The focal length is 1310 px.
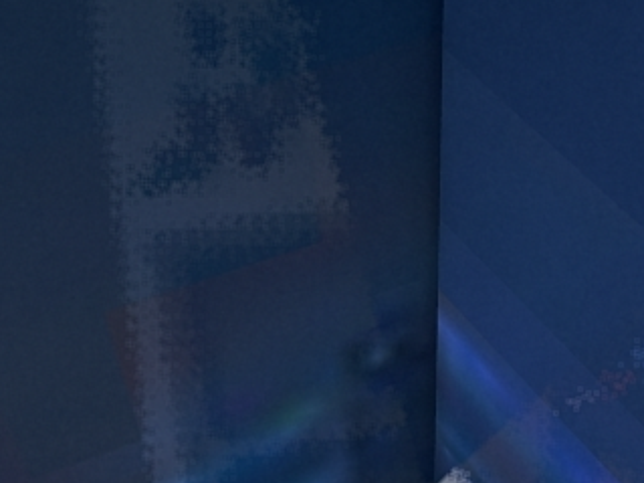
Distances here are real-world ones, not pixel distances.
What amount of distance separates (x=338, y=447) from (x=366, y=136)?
28.9cm

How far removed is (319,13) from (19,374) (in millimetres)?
273

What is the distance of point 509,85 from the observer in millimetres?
639

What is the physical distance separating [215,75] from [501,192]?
163mm

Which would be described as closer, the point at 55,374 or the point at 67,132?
the point at 67,132

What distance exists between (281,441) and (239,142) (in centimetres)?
27.8

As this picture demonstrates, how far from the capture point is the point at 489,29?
63.3cm

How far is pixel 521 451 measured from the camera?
0.82 m

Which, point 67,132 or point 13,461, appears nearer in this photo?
point 67,132

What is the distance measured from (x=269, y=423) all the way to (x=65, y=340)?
0.595ft

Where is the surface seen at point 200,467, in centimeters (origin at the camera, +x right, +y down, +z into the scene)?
(-8.2, 15.3, 88.0)

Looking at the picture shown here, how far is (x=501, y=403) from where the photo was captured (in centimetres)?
81.4

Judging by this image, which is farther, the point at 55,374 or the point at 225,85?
the point at 55,374

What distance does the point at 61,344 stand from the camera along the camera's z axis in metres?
0.75

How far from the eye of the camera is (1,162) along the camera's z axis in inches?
25.37

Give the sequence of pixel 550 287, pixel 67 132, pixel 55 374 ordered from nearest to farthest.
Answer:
pixel 67 132 → pixel 550 287 → pixel 55 374

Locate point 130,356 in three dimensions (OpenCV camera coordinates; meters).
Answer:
(-0.113, 0.068, 0.776)

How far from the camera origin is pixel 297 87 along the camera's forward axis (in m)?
0.68

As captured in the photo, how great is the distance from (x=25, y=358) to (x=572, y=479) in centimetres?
32.7

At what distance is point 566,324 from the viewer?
2.275ft

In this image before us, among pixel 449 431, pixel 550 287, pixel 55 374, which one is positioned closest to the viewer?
pixel 550 287

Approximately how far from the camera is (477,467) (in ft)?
2.95

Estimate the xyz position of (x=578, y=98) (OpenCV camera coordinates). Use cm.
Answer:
(11.6, -6.5, 59.1)
